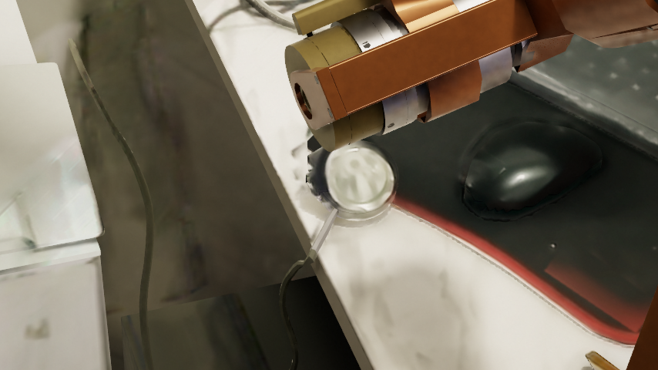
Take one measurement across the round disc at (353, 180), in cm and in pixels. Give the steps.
Actual span: about 5.7 cm
Opposite edges: (309, 188), (398, 174)
Apparent span = sqrt((398 - 309)^2 + (188 - 174)^2) = 90 px
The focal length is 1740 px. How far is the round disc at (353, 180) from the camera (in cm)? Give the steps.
Distance from the camera = focal length * actual span / apparent span = 1740 * 5.7 / 90 = 110.2 cm
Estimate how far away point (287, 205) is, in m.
1.122
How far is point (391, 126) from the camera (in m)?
0.889
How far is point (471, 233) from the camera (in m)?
1.085
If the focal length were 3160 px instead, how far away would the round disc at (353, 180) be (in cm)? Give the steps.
Distance from the camera = focal length * actual span / apparent span = 3160 * 5.7 / 90 = 200.1 cm
